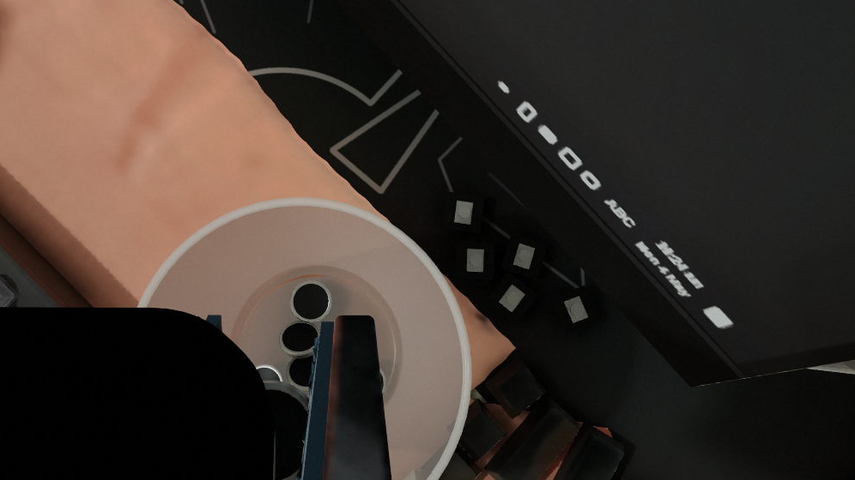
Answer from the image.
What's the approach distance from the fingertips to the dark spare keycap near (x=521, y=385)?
151 millimeters in the pointing direction.
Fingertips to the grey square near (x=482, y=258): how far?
189 millimeters in a straight line.
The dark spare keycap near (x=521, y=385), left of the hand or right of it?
Right for the dark spare keycap near (x=521, y=385).
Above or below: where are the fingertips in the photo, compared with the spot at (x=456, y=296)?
In the photo, the fingertips are below the spot at (x=456, y=296).
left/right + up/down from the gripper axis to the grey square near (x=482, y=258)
It's 63 millimeters right and 42 millimeters down in the gripper's frame.
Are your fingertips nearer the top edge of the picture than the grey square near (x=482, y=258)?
No.
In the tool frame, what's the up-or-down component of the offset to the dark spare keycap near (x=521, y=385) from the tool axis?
Go 86 millimeters down.
